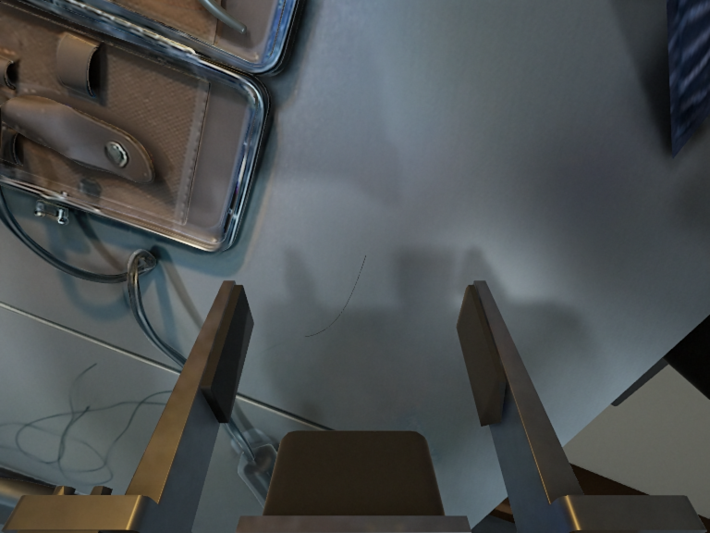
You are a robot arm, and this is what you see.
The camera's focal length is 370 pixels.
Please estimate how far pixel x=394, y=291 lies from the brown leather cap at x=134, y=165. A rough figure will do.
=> 14 cm
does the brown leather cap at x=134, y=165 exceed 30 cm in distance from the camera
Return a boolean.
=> false
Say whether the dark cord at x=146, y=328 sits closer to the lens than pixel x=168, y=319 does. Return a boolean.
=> true
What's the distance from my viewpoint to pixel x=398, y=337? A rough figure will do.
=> 22 cm
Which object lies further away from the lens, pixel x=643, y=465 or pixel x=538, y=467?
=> pixel x=643, y=465
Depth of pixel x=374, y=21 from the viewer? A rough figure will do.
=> 15 cm
